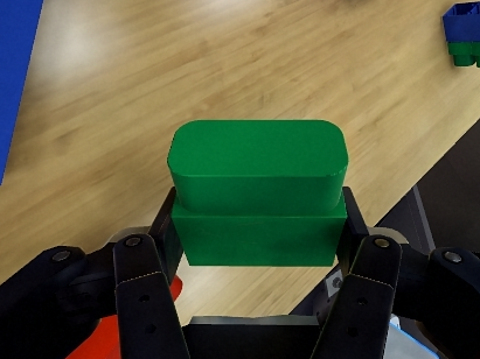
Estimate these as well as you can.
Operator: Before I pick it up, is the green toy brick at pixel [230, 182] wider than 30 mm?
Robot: yes
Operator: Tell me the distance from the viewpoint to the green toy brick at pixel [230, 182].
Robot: roughly 105 mm
